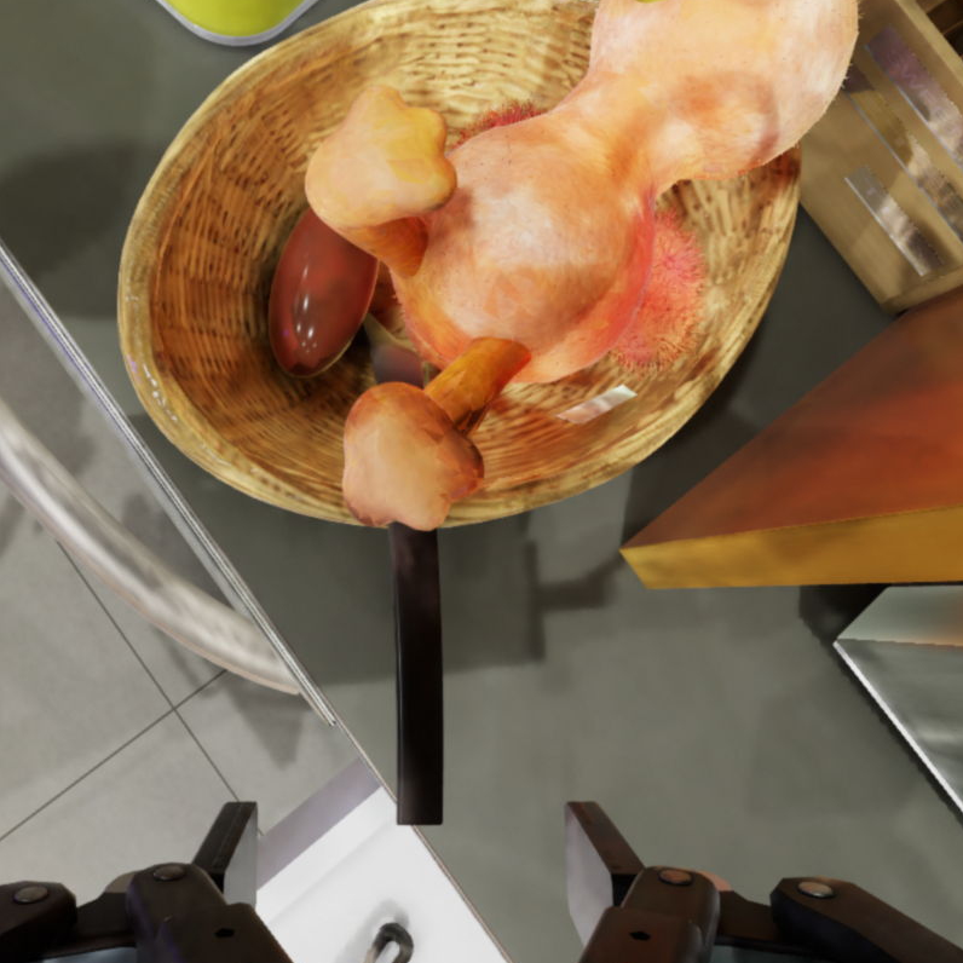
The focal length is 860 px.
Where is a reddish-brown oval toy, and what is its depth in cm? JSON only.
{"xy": [326, 298], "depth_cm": 28.2}
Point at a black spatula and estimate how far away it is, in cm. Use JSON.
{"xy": [427, 702], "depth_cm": 22.6}
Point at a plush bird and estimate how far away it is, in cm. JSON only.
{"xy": [490, 264], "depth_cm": 21.9}
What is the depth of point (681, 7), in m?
0.232
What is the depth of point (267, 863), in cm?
36.1
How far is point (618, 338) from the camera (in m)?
0.255
